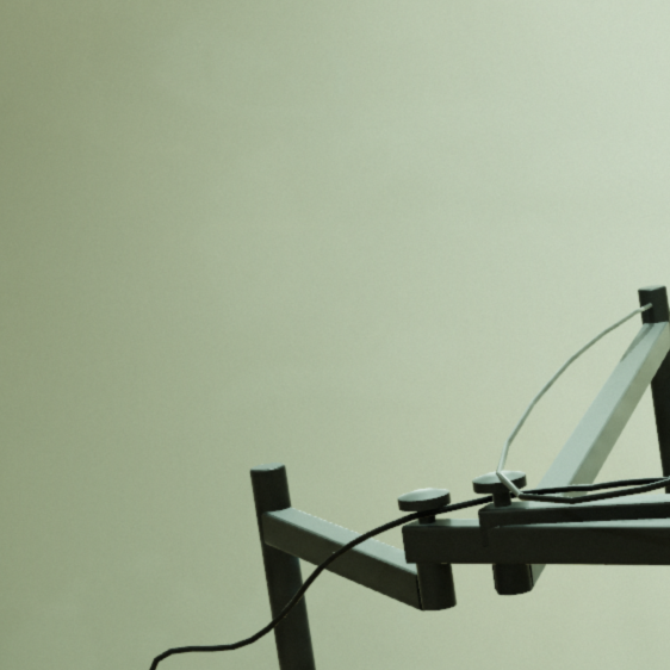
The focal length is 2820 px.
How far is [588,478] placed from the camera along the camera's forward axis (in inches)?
72.08

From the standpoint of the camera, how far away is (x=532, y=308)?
3505mm

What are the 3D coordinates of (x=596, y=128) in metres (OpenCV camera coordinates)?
(0.314, -0.248, 3.396)

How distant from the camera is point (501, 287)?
3527mm

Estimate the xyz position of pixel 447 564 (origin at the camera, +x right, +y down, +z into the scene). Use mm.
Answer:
(64, 130, 1608)

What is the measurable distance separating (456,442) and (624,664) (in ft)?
1.152

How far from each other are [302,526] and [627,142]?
165.6cm

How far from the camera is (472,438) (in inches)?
141.74

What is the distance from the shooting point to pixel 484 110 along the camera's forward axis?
3.491m

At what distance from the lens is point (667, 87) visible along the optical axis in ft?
10.910

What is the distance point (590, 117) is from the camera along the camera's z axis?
3398 millimetres

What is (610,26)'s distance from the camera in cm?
335.6

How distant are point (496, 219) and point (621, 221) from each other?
0.597 feet

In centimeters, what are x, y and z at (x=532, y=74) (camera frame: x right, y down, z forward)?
(24.0, -31.7, 343.7)

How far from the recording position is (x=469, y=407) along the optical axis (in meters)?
3.594
